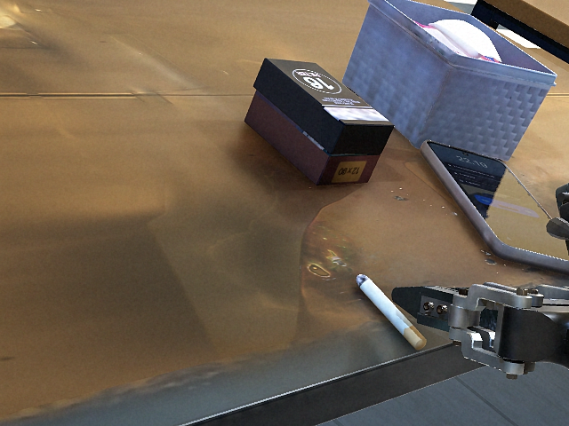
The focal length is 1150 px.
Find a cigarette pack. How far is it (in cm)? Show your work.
Pixel: (359, 130)
Edge pixels: (263, 60), (380, 153)
Apparent size = √((380 - 263)² + (153 - 60)²) = 149 px
Real size ≈ 10.9 cm
Distance from the camera = focal length × real size / apparent size = 1150 × 10.9 / 149 = 84.1 cm
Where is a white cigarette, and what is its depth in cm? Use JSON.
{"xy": [401, 321], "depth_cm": 64.7}
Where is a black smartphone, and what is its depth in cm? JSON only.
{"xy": [487, 200], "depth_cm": 86.9}
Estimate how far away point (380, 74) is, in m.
0.990
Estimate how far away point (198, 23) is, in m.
1.032
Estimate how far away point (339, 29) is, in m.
1.201
